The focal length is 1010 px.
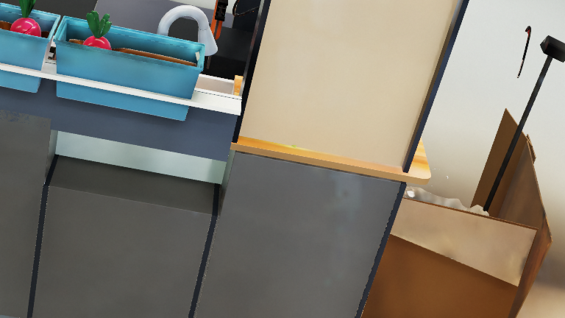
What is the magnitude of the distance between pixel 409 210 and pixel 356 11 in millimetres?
651

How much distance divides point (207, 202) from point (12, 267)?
42.0 centimetres

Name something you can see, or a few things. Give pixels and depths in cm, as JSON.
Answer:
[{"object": "light blue planter", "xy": [177, 69], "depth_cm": 177.3}, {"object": "red radish", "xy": [98, 30], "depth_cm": 175.9}, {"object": "grey faucet", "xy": [182, 11], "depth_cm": 184.5}]

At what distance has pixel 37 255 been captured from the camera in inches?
79.98

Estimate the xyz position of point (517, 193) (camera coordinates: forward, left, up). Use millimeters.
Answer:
(2616, -606, -90)

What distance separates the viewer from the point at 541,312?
2.67 m

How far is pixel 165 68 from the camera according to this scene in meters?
1.77

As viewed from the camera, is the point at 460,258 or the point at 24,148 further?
the point at 460,258

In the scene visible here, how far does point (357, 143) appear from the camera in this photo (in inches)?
76.56

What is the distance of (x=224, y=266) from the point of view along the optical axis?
2.05m

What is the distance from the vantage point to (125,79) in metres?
1.79

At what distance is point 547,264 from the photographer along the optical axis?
286.8cm

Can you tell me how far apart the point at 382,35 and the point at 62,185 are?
2.218ft

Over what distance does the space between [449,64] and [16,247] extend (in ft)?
7.38

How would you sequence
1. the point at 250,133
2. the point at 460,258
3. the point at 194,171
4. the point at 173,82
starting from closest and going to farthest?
the point at 173,82
the point at 250,133
the point at 194,171
the point at 460,258

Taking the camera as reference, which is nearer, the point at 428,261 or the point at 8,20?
the point at 8,20

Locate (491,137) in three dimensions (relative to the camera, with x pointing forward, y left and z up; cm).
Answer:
(344.2, -70.8, 7.4)

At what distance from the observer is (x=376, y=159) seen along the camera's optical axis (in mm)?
1965
